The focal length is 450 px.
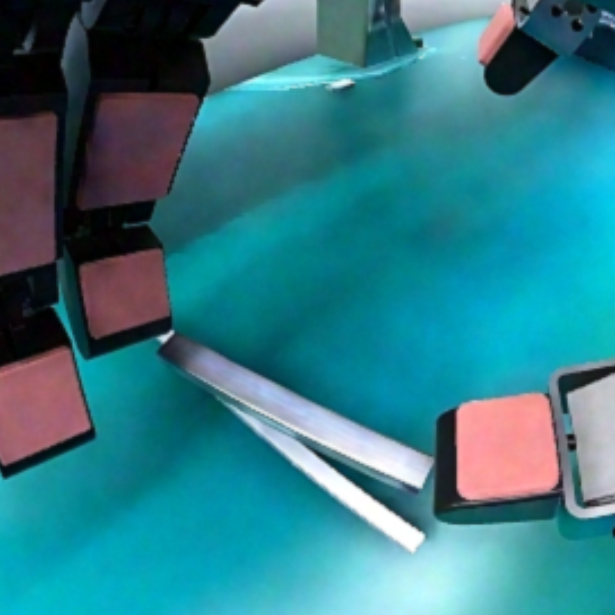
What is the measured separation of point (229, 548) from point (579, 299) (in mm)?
152

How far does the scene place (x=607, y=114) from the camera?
0.264 metres

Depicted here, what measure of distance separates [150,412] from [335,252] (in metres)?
0.096

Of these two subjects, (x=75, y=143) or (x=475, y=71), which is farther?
(x=475, y=71)

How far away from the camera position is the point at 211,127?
27.2 cm

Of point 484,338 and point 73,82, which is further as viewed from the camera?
point 484,338

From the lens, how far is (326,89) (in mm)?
300

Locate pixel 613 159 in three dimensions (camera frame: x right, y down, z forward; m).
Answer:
(0.187, -0.088, 0.222)

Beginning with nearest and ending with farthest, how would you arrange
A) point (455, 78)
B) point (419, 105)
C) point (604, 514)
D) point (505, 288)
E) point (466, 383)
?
point (604, 514)
point (466, 383)
point (505, 288)
point (419, 105)
point (455, 78)

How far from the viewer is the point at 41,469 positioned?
0.419 ft

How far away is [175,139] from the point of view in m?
0.094

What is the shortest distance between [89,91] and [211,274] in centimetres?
11.3

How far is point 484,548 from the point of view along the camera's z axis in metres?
0.104

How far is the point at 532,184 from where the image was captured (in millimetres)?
207

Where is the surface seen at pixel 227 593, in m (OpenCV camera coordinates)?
(-0.022, 0.076, 0.103)

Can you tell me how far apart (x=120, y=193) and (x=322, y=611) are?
0.371 feet

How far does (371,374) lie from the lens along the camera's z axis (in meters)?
0.145
